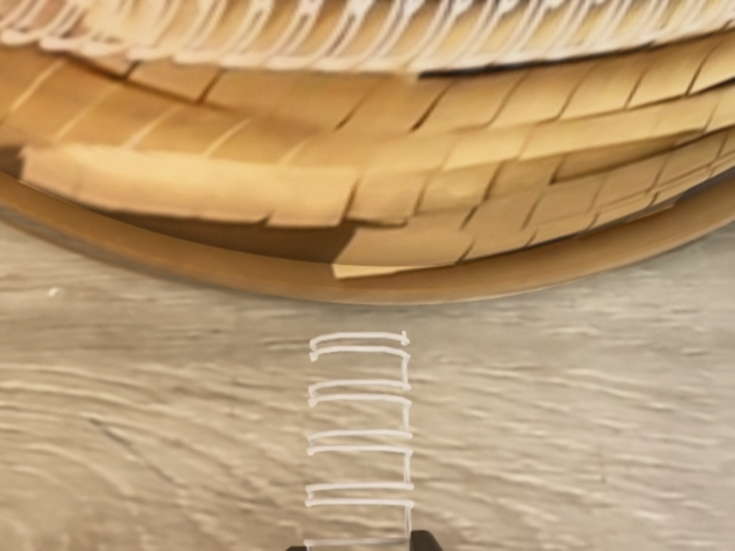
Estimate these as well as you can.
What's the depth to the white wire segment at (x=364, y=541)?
It's about 10.5 centimetres away.
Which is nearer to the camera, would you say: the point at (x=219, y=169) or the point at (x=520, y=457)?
I'd say the point at (x=219, y=169).
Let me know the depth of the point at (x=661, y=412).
It's 18.3 centimetres away.
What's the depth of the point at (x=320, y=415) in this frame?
18.3 centimetres.
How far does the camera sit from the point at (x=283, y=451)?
It's roughly 18.0 centimetres from the lens.
